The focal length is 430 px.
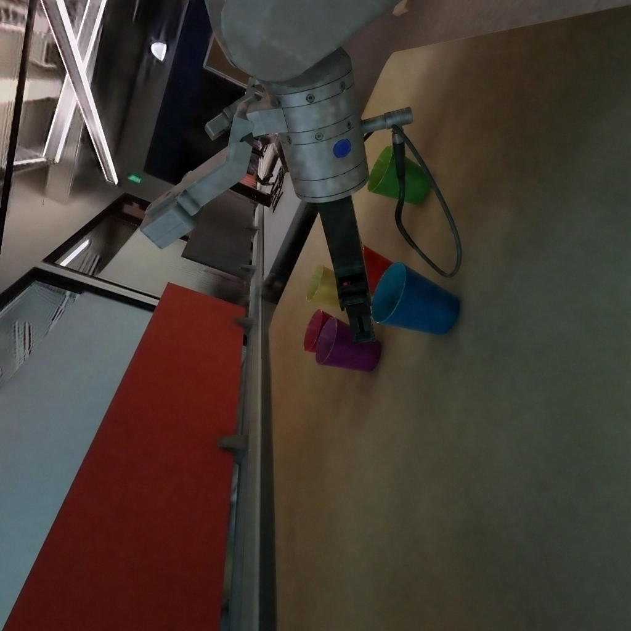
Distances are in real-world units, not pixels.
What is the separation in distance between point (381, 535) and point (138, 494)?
0.541 metres

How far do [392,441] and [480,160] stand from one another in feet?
1.241

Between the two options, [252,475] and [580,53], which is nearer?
[580,53]

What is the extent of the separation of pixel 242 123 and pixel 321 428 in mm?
590

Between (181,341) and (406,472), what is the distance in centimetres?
97.7

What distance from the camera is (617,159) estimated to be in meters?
0.360

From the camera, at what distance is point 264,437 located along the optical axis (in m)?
1.063

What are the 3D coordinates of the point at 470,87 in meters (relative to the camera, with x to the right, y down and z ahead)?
(0.236, -0.346, 0.660)

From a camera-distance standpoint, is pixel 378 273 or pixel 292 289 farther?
pixel 292 289

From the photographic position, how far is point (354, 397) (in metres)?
0.685

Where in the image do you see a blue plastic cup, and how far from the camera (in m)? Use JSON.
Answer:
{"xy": [411, 289], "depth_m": 0.468}

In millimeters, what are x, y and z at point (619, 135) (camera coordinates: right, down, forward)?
(257, -152, 366)

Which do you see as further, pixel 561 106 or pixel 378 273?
pixel 378 273

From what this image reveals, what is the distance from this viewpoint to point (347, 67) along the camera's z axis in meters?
0.261

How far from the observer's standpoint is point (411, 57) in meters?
0.992

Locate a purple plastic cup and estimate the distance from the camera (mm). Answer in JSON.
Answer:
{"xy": [361, 355], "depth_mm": 632}

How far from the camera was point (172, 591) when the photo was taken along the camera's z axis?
71.2 cm

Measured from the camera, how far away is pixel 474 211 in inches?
21.13

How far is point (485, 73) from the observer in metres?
0.631
